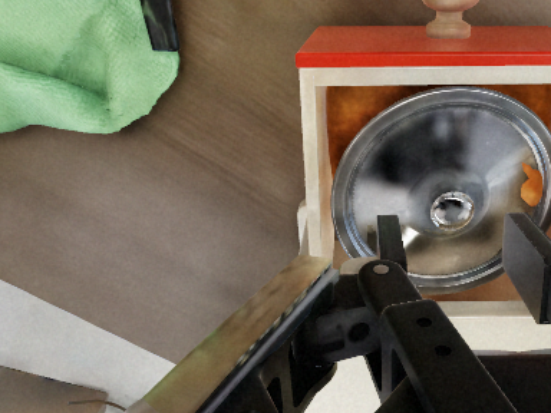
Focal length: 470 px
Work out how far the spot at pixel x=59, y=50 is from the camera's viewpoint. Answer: 25.7 cm
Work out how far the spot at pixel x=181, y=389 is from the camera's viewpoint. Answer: 8.3 cm
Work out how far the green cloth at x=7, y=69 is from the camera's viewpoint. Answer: 26.2 cm
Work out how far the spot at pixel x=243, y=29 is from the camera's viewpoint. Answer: 24.5 cm
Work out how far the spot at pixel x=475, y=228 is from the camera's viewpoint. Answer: 19.4 cm
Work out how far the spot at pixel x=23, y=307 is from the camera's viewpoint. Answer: 138.3 cm
